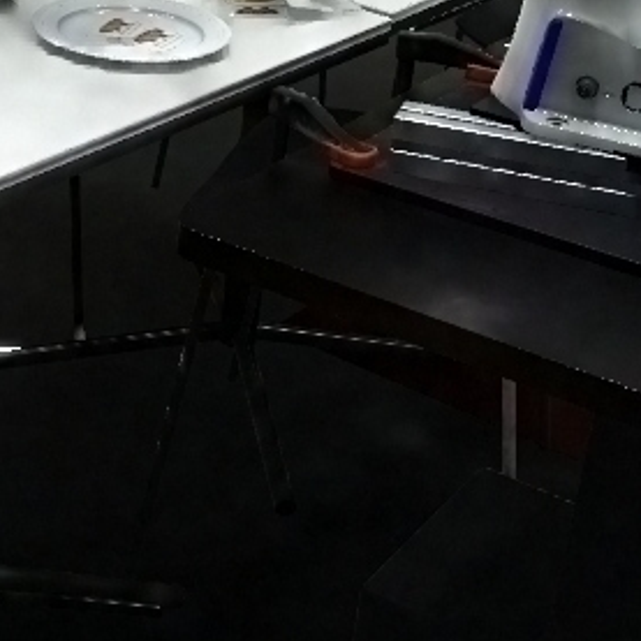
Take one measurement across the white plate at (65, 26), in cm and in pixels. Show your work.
Actual span ≈ 18.9 cm
Edge pixels: (32, 18), (231, 37)
Apparent span = sqrt((231 - 32)^2 + (37 - 18)^2) = 200 px
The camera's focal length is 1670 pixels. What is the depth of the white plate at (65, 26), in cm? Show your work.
Distance from the camera = focal length * actual span / apparent span = 1670 * 18.9 / 200 = 157.8 cm
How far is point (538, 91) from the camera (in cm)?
126.3
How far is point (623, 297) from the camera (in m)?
1.147
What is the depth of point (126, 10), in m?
1.654
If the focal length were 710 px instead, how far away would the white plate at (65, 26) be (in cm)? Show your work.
Distance from the camera = focal length * actual span / apparent span = 710 * 18.9 / 200 = 67.1 cm
